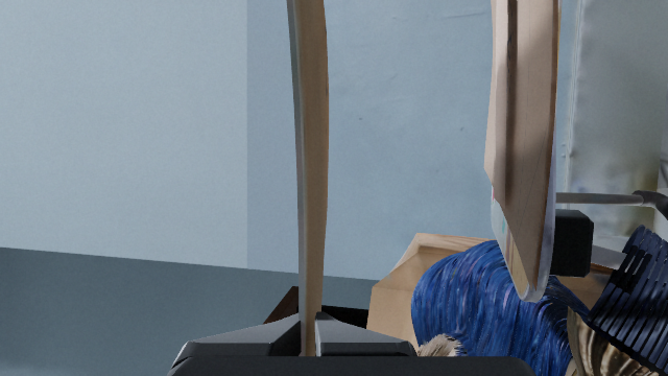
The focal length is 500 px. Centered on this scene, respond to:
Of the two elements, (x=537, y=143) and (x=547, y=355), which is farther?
(x=547, y=355)

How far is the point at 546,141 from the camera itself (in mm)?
309

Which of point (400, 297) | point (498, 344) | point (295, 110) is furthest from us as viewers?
point (400, 297)

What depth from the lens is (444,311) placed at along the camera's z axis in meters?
0.62

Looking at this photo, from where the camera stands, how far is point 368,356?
96mm

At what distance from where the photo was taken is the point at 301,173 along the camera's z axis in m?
0.14

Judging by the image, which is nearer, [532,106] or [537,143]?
[537,143]

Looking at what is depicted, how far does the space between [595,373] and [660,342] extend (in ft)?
0.26

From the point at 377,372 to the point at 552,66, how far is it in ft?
0.90

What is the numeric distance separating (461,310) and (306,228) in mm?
514

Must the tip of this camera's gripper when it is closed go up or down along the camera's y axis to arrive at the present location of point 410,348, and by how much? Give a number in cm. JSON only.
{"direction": "up", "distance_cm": 1.7}

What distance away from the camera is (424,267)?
817 millimetres

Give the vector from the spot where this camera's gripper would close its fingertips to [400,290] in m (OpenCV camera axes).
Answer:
(0.120, 0.124, 0.671)

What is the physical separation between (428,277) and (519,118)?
274 millimetres

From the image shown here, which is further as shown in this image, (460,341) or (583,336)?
(460,341)

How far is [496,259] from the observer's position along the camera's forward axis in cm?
63.3

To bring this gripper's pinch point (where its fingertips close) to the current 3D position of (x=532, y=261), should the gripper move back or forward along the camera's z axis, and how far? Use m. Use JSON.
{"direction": "forward", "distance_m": 0.153}

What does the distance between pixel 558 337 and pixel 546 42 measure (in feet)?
1.16

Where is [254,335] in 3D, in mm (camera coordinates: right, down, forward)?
(-18, 33, 112)

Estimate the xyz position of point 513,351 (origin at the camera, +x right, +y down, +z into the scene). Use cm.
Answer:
(19.7, 18.0, 55.0)

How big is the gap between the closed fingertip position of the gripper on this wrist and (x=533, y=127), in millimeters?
259

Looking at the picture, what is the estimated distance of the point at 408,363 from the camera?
95 millimetres

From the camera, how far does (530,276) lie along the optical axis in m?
0.33

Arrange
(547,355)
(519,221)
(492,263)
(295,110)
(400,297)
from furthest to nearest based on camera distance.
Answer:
(400,297)
(492,263)
(547,355)
(519,221)
(295,110)

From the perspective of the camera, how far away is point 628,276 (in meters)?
0.39

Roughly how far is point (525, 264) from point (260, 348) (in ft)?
0.99

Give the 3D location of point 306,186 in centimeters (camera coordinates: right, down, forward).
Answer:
(-0.8, 0.0, 14.9)
